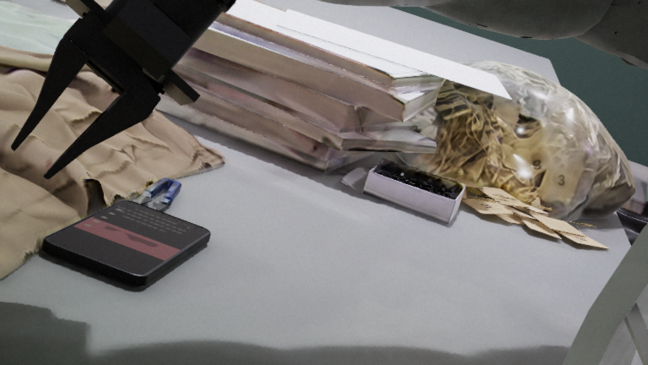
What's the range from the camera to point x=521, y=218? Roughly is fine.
5 ft
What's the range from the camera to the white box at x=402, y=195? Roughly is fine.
4 ft
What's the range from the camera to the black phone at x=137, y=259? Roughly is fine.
3 ft
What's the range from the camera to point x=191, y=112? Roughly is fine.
5 ft
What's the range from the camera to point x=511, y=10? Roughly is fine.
3 ft
